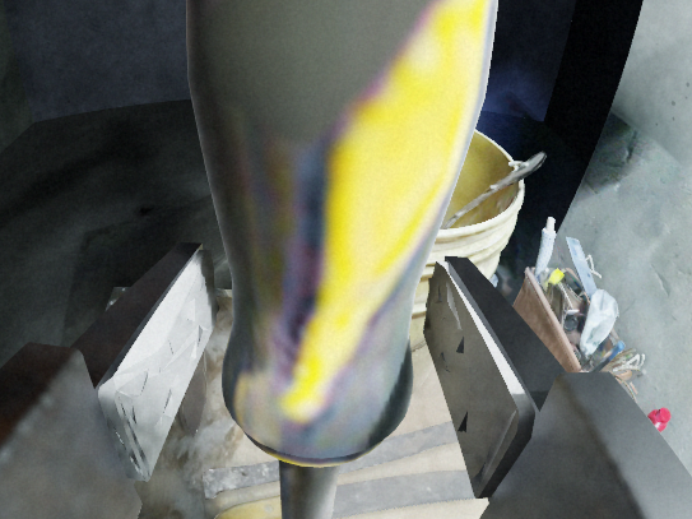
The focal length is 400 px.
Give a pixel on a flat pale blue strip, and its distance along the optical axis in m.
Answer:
(574, 246), 0.667 m

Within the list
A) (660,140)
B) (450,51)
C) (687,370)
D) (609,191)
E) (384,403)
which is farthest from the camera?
(609,191)

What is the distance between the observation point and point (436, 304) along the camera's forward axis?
2.58 inches

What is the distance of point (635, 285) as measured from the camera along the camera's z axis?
1.870ft

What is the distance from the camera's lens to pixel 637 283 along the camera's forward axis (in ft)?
1.85

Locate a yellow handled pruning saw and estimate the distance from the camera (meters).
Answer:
[451,485], 0.503 meters

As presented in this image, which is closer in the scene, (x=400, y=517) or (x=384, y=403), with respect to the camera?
(x=384, y=403)

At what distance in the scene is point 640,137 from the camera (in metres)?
0.54

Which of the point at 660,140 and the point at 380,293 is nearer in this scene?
the point at 380,293

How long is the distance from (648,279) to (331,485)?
0.68 m

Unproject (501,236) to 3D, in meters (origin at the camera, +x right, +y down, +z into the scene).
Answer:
(0.162, -0.026, 0.395)

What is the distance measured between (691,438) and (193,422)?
0.76 metres

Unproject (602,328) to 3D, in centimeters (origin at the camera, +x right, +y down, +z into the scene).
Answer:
(43.1, 10.3, 56.8)

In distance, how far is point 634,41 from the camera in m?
0.51

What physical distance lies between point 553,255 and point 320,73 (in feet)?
3.06

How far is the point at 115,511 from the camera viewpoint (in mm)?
32

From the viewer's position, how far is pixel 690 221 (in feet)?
1.47

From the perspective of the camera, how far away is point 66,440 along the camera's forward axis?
0.03m

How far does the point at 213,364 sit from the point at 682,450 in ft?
2.56
